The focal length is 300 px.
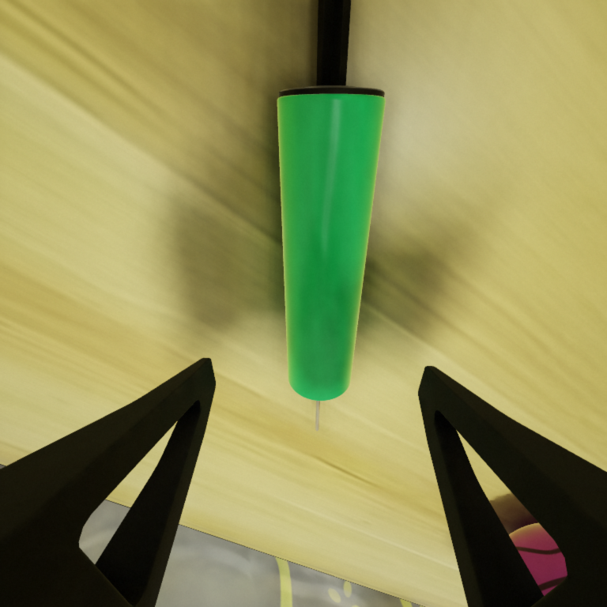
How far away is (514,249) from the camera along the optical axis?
0.119 m

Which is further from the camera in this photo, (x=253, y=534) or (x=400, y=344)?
(x=253, y=534)

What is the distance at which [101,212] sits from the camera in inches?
4.66

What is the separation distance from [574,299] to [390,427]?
0.113m

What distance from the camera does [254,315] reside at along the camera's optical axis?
5.56 inches

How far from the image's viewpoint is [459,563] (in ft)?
0.262

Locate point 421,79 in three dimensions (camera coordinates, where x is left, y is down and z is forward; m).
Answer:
(-0.037, -0.070, 0.092)

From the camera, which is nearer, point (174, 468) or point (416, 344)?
point (174, 468)

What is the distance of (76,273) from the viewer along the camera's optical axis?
13.4 centimetres

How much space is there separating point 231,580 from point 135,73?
384 millimetres

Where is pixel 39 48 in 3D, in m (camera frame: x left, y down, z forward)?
(0.082, -0.080, 0.092)

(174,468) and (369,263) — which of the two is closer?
(174,468)

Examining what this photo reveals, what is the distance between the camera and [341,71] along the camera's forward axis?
0.076 meters

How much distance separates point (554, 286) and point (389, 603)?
0.397 metres

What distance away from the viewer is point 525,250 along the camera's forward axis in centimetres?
11.9

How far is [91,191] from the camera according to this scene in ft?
0.375

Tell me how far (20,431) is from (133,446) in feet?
0.690
